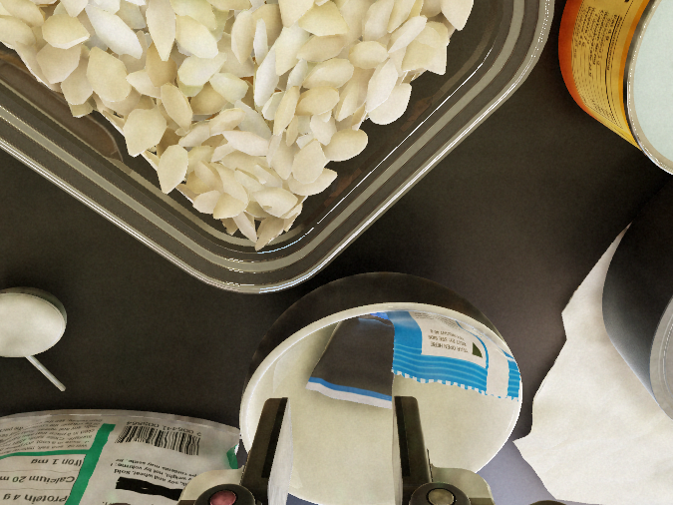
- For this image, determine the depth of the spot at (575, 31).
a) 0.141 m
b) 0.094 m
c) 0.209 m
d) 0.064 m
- c
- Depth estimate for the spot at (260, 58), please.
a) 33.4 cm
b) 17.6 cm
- b
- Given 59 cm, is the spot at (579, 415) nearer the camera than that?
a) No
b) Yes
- b
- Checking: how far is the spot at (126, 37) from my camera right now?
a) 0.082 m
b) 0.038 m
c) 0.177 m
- c
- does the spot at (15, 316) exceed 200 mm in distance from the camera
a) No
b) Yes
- b
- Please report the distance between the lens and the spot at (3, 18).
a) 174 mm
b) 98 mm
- a
